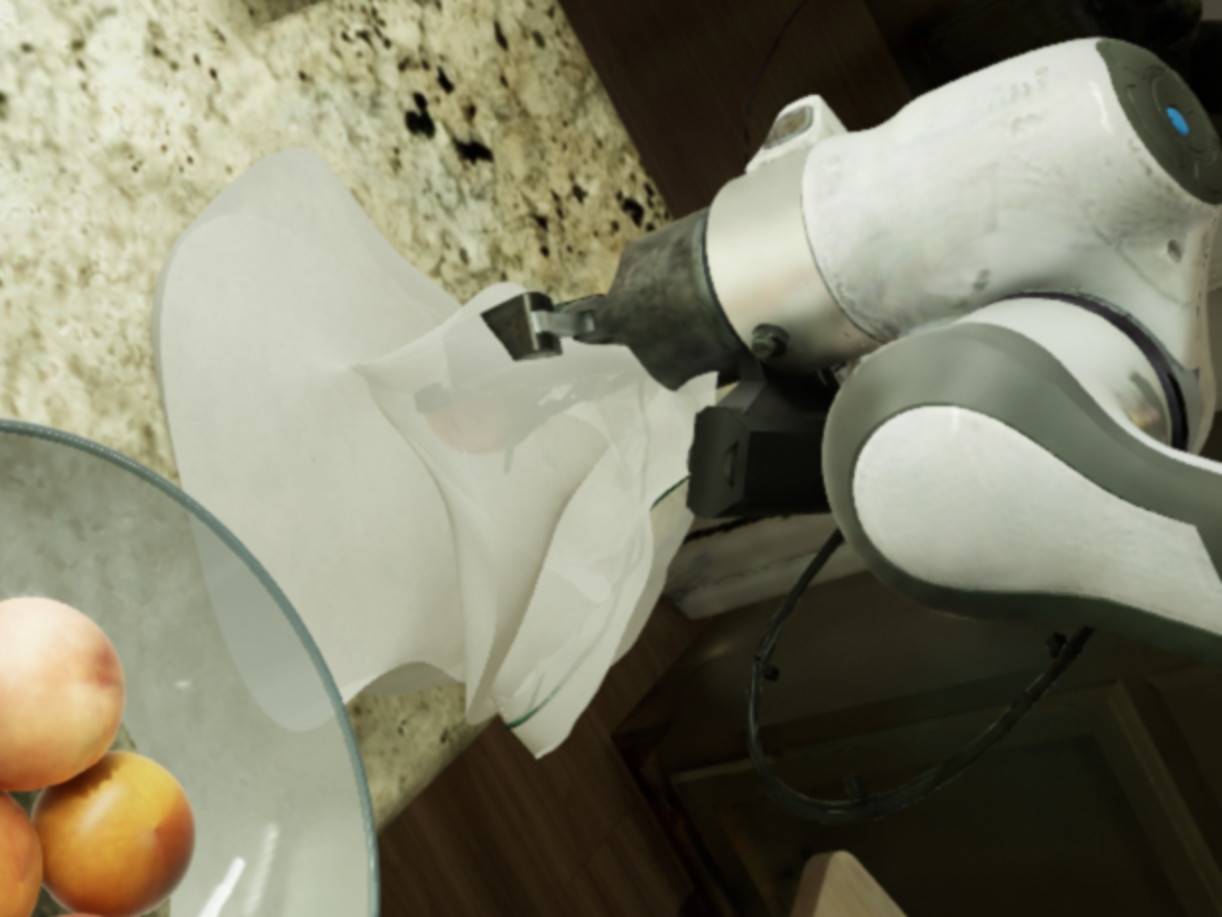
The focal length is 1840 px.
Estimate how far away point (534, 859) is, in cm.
220.8
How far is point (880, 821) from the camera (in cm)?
208.0
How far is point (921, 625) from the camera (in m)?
2.150
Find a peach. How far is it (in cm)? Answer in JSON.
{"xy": [33, 703], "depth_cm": 62.2}
